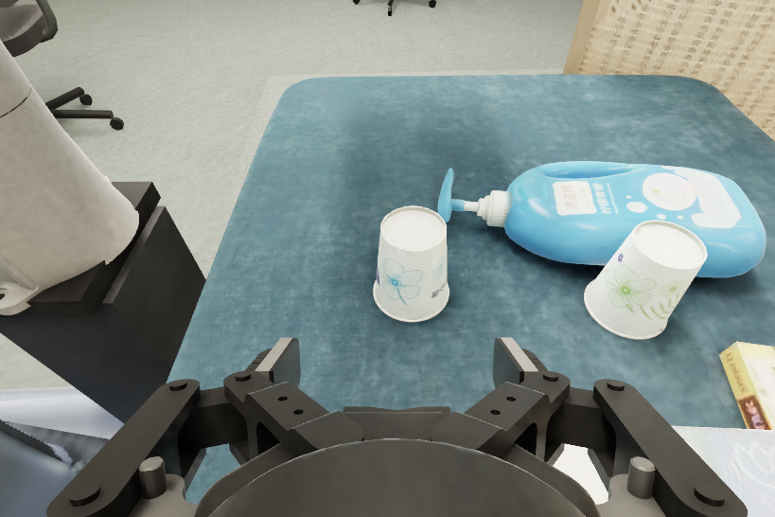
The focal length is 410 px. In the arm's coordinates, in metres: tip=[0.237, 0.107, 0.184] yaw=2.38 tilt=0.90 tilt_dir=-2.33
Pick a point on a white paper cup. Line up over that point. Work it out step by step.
White paper cup: at (405, 285)
Where the gripper would land: (397, 431)
Error right in the image ≈ 0.007 m
Error up in the image ≈ 0.119 m
Image right, in the arm's axes = (cos(yaw), sin(yaw)) = (cos(2.38), sin(2.38)) = (-0.724, 0.690)
Image up, in the arm's axes = (-sin(yaw), cos(yaw)) = (-0.690, -0.724)
Move = error right × image right + error up × image up = 0.007 × (-0.724, 0.690) + 0.119 × (-0.690, -0.724) = (-0.087, -0.081) m
Goal = tip + move = (0.237, 0.107) + (-0.087, -0.081) = (0.150, 0.026) m
Length of the move = √((-0.087)² + (-0.081)²) = 0.119 m
Lined up before moving (within 0.02 m)? 0.119 ≥ 0.02, so no
